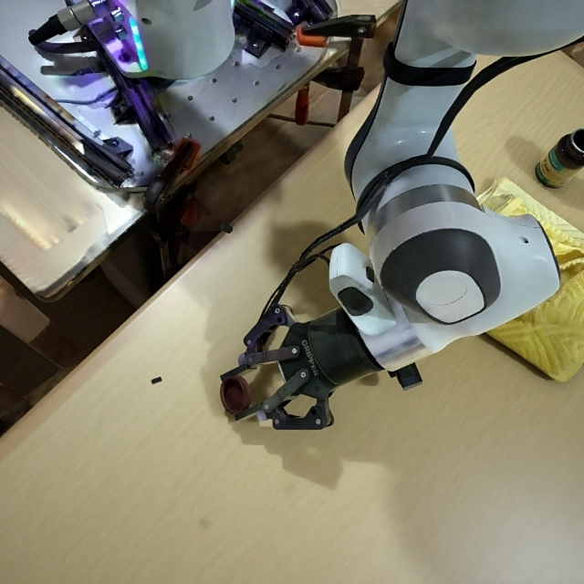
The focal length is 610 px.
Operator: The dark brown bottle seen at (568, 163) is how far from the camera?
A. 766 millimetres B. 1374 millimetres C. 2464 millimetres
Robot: A. 766 millimetres
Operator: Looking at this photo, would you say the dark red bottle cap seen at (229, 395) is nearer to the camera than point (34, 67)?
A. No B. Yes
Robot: B. Yes
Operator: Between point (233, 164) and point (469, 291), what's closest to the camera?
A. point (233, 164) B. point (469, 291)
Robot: B. point (469, 291)
